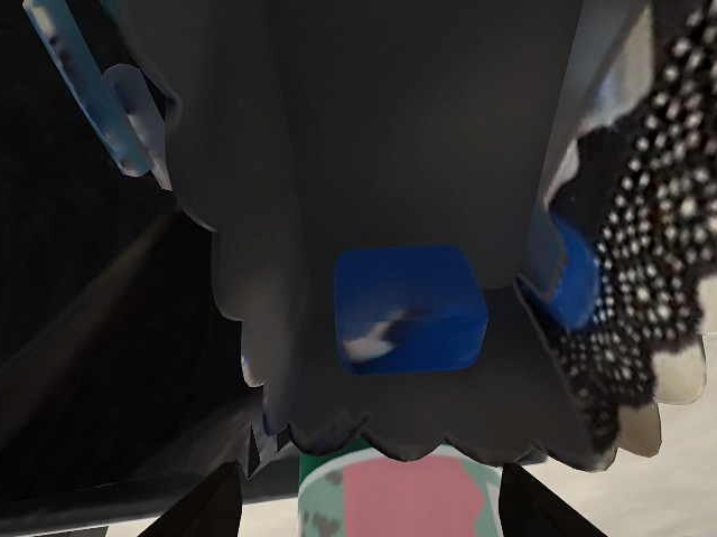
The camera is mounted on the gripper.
Give the depth of the blue soap bar seen at (379, 308) relative to the camera. Give it in meters. No need to be exact.
Approx. 0.14 metres

Of the two, the point at (589, 354) and the point at (89, 75), which one is farther back?
The point at (89, 75)

Is the point at (533, 229) nearer to the point the photo was taken from than the point at (300, 86)? Return a boolean.
False

Need depth of the point at (463, 88) from the camera. Give it in meters. No need to be exact.
Approx. 0.14 metres

Depth estimate for the point at (375, 514), please. Give it in meters. No need to be exact.
Approx. 0.15 metres

